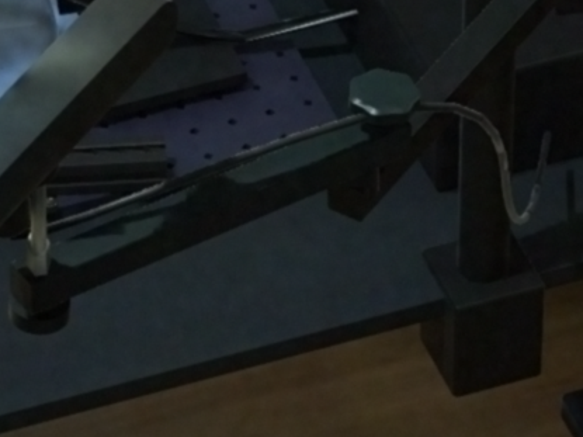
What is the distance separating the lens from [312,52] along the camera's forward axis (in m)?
3.076

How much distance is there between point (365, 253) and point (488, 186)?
4.61 inches

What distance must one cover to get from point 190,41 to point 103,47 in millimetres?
864

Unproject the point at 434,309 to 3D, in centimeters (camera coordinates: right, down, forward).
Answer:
(8.7, 5.6, 290.8)

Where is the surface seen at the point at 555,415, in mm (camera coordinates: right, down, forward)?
(221, 164, 3985)

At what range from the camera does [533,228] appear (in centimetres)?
295.0

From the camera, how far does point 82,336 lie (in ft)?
9.454

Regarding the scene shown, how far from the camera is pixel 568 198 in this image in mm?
2970

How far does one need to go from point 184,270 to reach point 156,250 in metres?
0.651

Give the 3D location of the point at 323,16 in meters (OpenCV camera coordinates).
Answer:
(0.021, -0.129, 3.046)

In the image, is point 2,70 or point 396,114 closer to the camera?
point 396,114

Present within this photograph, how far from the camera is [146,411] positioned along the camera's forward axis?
399.2cm

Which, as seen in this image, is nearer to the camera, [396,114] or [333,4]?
[396,114]

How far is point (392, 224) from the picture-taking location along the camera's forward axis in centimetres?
295.4

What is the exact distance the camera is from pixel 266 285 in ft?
9.559

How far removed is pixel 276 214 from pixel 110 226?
69.7cm

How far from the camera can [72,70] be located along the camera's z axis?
216.7cm

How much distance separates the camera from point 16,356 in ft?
9.414

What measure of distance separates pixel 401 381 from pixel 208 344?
1151 millimetres

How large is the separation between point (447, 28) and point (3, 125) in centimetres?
84.6
